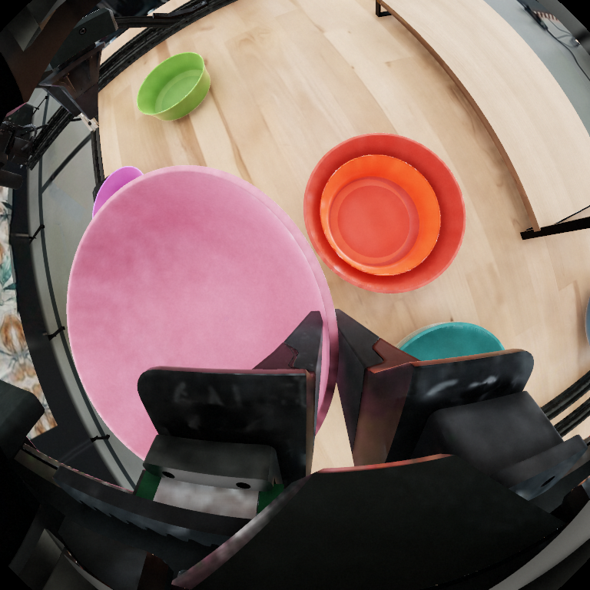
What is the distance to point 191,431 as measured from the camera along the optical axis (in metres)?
0.043

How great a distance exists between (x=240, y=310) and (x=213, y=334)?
26 millimetres

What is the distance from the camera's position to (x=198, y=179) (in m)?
0.101

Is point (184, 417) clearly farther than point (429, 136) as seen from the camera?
No

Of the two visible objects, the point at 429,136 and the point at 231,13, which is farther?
the point at 231,13

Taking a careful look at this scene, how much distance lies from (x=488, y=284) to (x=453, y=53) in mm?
300

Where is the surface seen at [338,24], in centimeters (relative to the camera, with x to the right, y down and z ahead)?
(6.6, -41.5, 26.5)

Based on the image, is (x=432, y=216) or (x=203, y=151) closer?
(x=432, y=216)

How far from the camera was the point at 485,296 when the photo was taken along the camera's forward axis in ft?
0.879

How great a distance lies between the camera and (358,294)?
0.972ft

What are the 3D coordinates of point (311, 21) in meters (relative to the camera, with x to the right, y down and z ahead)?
(0.026, -0.430, 0.272)

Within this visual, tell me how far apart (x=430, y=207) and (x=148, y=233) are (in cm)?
24.7

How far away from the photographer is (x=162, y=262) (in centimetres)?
16.0

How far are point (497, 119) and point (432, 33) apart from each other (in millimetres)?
150

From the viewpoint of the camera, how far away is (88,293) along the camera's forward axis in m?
0.126

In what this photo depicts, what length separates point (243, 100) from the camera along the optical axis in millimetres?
302

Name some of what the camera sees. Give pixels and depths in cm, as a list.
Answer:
- small orange bowl (356, 212): 27.7 cm
- green bowl (187, 81): 31.2 cm
- wooden shelf (472, 54): 19.7 cm

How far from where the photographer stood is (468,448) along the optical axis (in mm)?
30
